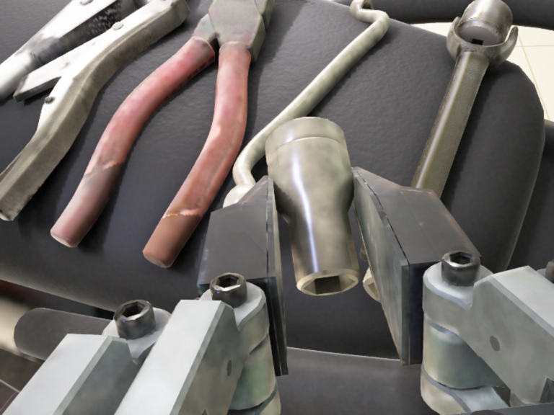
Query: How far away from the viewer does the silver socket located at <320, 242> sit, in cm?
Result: Depth: 11.6 cm.
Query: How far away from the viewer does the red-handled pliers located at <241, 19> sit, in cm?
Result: Depth: 26.9 cm.
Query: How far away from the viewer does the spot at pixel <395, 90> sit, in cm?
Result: Depth: 24.7 cm.
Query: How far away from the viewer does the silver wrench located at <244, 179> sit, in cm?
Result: Depth: 20.1 cm.
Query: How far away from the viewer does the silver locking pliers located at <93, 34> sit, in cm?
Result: Depth: 29.3 cm.
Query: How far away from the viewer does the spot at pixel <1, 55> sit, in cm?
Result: Depth: 31.5 cm.
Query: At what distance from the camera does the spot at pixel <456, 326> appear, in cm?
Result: Roughly 7.1 cm from the viewpoint.
